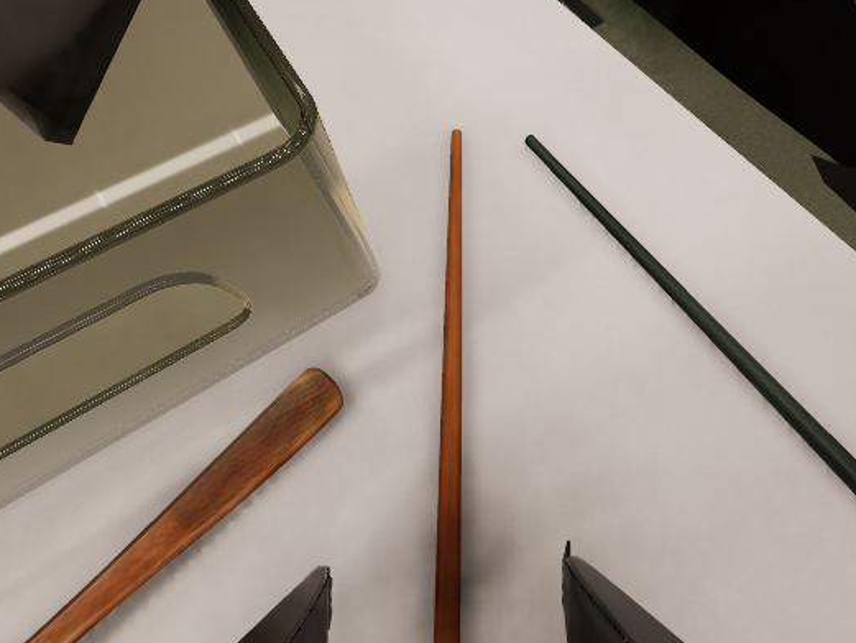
Operator question: is the brown wooden spoon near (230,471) to the gripper's left in this view? Reply YES or NO.
YES

Is the brown wooden chopstick near (446,596) within 3 centimetres of the gripper's line of approach? Reply YES or NO.
YES

The point at (147,576), left or right of the fingertips, and how much? Don't use digits.
eight centimetres left

How far across, left or right, is the point at (610,224) from the jaws? Don't use digits.
six centimetres right

How deep is the brown wooden spoon relative to the fingertips, in the gripper's pointing direction? Don't use digits.
three centimetres

